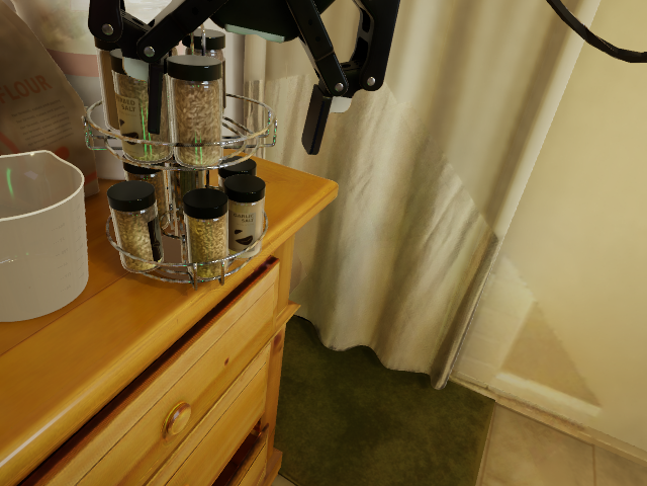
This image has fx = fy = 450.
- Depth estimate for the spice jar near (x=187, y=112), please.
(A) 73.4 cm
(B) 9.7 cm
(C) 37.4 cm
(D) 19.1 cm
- C
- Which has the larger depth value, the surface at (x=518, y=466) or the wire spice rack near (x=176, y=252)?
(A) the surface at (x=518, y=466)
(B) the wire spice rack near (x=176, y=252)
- A
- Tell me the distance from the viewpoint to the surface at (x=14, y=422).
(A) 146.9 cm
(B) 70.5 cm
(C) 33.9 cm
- C
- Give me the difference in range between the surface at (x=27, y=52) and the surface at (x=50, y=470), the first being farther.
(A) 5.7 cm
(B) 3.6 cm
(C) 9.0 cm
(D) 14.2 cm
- C
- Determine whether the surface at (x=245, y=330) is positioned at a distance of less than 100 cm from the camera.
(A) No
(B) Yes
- B
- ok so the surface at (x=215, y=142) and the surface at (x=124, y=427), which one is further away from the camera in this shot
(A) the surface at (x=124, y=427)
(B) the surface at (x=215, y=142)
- A
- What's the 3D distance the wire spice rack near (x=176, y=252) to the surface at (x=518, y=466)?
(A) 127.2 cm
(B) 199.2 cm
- A
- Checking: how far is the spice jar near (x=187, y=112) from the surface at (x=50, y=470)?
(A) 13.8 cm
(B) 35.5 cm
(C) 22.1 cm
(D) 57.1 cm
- B
